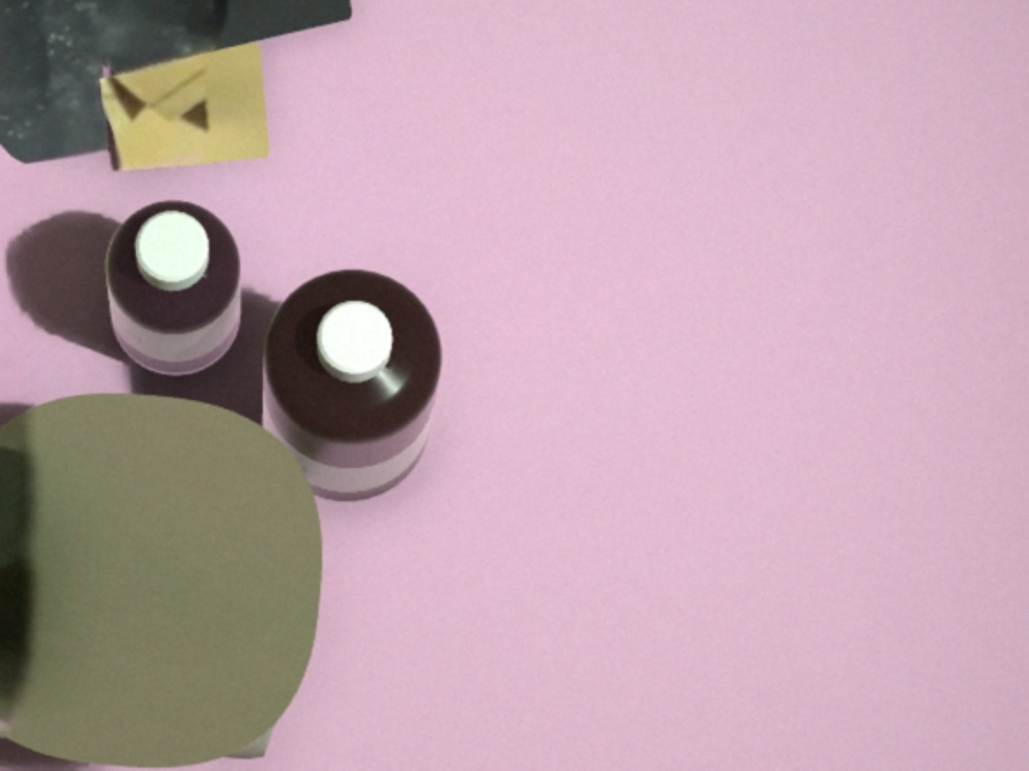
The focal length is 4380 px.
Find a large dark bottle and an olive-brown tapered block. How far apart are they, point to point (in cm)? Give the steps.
Large dark bottle: pixel (342, 369), depth ≈ 110.5 cm
Olive-brown tapered block: pixel (188, 627), depth ≈ 112.3 cm
Gap across the image ≈ 7.7 cm
Depth gap = 112.3 - 110.5 = 1.8 cm
Straight-line distance = √(gap across the image² + depth gap²) = √(7.7² + 1.8²) = 7.9 cm
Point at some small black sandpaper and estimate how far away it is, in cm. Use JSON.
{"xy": [46, 7], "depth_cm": 122.5}
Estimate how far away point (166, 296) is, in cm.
114.3
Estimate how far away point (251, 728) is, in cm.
111.6
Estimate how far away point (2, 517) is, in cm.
112.8
